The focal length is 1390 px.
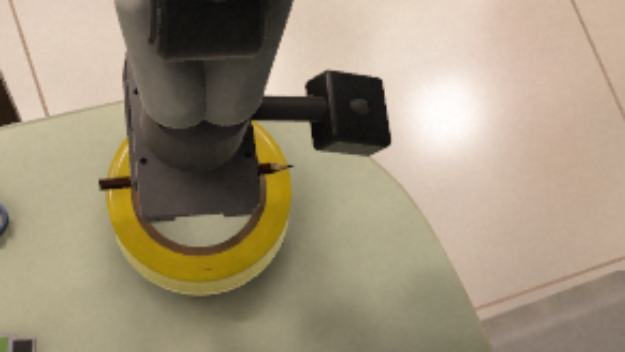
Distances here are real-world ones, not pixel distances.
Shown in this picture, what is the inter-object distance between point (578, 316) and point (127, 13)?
932mm

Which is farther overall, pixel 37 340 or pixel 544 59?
pixel 544 59

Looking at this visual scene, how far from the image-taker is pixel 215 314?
35.41 inches

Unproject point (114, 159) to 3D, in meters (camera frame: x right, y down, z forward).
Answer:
(-0.126, -0.010, 0.882)

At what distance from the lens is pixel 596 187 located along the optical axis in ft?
5.660

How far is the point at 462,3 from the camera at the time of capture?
1.790 meters

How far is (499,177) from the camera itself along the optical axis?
5.651 ft

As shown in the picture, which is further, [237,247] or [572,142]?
[572,142]

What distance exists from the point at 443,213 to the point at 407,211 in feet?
2.571

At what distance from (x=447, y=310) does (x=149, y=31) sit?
0.340 meters

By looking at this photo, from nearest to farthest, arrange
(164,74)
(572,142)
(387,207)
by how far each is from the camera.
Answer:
(164,74) < (387,207) < (572,142)

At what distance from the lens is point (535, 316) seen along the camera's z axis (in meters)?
1.485

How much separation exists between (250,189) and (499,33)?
1083 mm

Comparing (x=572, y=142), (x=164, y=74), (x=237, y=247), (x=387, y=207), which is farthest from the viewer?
(x=572, y=142)

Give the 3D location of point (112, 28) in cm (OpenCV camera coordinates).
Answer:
(-25.3, -18.6, 175.3)

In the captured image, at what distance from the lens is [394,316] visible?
905mm

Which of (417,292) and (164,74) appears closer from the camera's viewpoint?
(164,74)

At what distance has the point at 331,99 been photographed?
75.4 cm

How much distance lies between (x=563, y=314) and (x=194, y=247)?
71.1 cm

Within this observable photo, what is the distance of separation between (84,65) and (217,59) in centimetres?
108.1

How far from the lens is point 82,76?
1732 millimetres

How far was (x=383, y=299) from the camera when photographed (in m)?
0.908

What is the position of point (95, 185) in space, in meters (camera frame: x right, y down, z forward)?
(-0.144, 0.006, 0.921)
